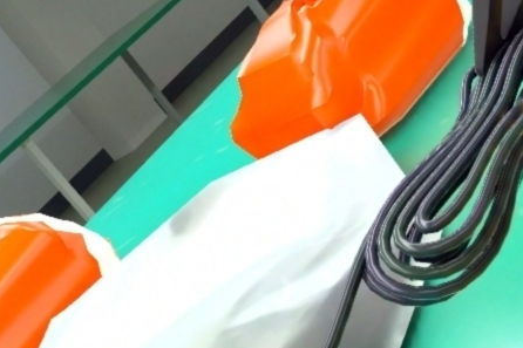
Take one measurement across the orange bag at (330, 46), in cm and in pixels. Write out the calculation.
Physical span ≈ 16.3 cm
Edges: (280, 4), (408, 111)
Span in the image = √((408 − 280)² + (111 − 4)²) = 167 px
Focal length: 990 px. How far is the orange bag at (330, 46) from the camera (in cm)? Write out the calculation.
Distance = focal length × physical span ÷ span in the image = 990 × 16.3 ÷ 167 = 96.6 cm
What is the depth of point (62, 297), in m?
1.020
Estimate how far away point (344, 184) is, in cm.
80.8
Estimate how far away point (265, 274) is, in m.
0.809
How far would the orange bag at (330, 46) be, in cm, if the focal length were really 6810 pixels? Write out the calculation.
Distance = focal length × physical span ÷ span in the image = 6810 × 16.3 ÷ 167 = 664.7 cm
